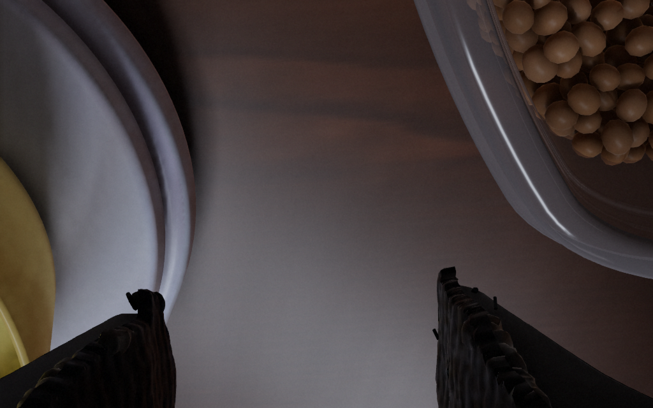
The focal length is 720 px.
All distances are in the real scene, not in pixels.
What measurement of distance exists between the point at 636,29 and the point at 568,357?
0.11 m

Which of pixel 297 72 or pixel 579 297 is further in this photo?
pixel 579 297

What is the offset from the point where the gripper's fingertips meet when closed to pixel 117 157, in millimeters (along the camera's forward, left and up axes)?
(67, 44, 29)

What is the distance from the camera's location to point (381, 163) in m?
0.20

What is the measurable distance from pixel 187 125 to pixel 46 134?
0.05 m

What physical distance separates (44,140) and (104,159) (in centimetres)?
1.4

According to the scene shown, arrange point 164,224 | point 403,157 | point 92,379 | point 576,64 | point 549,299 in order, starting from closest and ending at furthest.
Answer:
point 92,379, point 576,64, point 164,224, point 403,157, point 549,299

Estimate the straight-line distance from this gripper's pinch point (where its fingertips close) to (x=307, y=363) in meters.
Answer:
0.14

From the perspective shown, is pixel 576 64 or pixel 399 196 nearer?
pixel 576 64

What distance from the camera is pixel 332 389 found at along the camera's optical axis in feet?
0.78

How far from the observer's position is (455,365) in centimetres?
7.2

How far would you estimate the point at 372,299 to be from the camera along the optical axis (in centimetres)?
22.3

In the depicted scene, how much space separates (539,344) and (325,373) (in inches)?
6.85

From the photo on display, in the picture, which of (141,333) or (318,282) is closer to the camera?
(141,333)

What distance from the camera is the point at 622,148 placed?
0.15 m

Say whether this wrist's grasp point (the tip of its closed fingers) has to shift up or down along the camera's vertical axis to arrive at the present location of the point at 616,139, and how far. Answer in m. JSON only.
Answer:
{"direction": "up", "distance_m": 0.032}

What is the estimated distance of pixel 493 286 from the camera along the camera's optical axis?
0.22 m

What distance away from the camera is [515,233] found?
8.41 inches

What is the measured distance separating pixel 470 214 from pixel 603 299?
5.3cm

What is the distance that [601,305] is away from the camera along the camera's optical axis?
22.4 centimetres

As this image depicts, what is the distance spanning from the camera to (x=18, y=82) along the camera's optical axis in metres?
0.15

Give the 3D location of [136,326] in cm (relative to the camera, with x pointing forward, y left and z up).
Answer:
(7.6, 2.0, -1.3)

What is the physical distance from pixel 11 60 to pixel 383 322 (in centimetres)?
13.1

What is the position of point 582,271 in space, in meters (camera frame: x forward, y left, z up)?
(0.219, -0.078, -0.021)

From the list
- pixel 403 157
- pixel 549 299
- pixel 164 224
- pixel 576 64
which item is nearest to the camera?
pixel 576 64

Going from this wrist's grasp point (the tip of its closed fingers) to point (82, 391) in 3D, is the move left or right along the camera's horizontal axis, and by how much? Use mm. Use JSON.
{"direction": "left", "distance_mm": 17}

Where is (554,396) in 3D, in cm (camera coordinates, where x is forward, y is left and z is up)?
(5.4, -1.7, -1.4)
